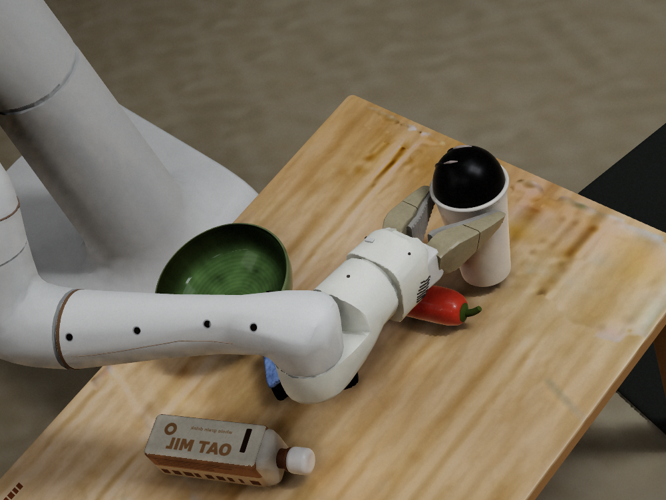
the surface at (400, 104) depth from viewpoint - 8 feet
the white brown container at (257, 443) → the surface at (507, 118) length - 4 feet
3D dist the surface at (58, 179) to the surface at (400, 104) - 3 feet
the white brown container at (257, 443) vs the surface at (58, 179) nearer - the white brown container at (257, 443)
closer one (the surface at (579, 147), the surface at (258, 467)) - the surface at (258, 467)
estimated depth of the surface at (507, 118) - 7 feet
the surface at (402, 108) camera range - 8 feet
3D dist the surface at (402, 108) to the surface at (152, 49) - 2 feet
